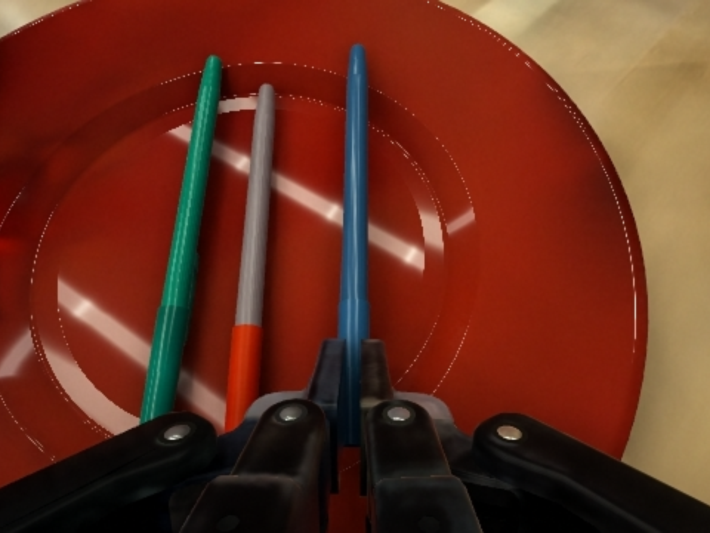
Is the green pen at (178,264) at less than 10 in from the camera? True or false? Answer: true
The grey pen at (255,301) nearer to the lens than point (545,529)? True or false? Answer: false
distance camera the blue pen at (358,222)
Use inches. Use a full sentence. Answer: The blue pen at (358,222) is at a depth of 5.4 in.
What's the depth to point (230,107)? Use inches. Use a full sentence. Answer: Along the camera's viewing axis, point (230,107) is 7.6 in out.
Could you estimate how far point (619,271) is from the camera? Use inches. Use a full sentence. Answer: The camera is separated from point (619,271) by 5.2 in.
